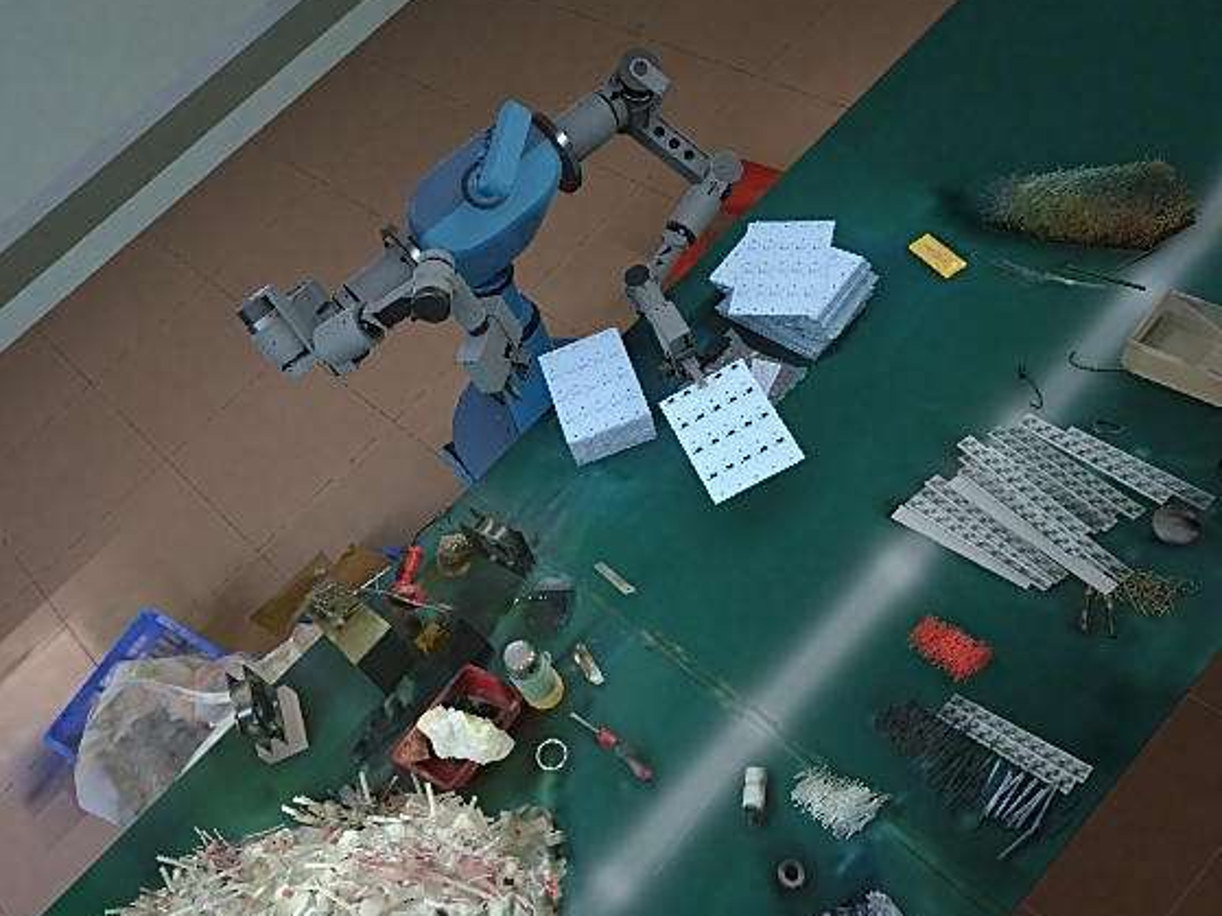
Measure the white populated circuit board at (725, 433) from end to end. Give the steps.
Actual size ≈ 16.7 cm
Opposite edges: (688, 454), (773, 407)
Apparent size = √((773 - 688)² + (454 - 407)²) = 97 px
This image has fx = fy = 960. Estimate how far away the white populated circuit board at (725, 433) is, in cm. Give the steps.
Distance from the camera = focal length × actual size / apparent size = 960 × 16.7 / 97 = 165.3 cm
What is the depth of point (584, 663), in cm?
171.1
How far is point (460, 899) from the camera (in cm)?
141.0
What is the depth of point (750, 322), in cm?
194.3
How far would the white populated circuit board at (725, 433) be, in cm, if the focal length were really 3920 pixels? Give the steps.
Distance from the camera = focal length × actual size / apparent size = 3920 × 16.7 / 97 = 674.9 cm
